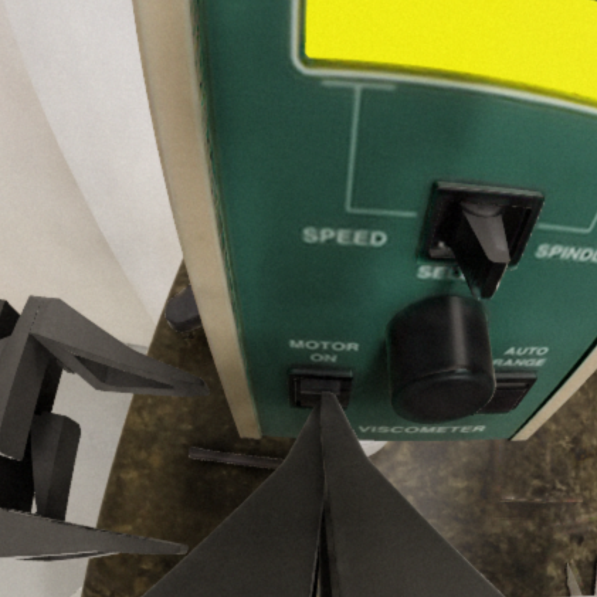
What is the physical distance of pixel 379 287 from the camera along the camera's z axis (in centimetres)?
8.3

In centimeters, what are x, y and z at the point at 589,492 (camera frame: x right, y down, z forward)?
(25.1, 17.5, 30.3)

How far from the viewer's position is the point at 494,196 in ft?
0.206

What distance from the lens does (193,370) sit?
379 millimetres

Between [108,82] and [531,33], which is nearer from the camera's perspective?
[531,33]

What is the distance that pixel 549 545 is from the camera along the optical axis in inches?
11.21

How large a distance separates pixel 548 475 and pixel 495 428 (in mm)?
259

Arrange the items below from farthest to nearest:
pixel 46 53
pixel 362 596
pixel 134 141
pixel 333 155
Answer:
pixel 134 141
pixel 46 53
pixel 333 155
pixel 362 596

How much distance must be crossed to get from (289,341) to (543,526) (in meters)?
0.334

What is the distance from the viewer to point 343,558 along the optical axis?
1.86 inches

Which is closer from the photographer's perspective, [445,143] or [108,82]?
[445,143]

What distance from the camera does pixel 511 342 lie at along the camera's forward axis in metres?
0.095

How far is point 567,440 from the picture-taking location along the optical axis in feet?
1.082

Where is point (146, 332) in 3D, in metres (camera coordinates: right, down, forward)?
(-0.448, 0.102, 1.252)

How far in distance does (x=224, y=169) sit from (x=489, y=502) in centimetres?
34.9

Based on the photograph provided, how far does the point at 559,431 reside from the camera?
0.335 meters

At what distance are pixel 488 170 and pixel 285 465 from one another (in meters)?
0.060

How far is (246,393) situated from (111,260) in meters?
0.916

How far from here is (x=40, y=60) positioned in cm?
45.1

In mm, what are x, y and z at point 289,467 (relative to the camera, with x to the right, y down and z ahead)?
(-2, 30, 74)

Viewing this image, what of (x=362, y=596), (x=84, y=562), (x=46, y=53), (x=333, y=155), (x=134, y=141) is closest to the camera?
(x=362, y=596)

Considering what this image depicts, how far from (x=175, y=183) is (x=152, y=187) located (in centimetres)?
62.7

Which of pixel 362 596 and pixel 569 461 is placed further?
pixel 569 461
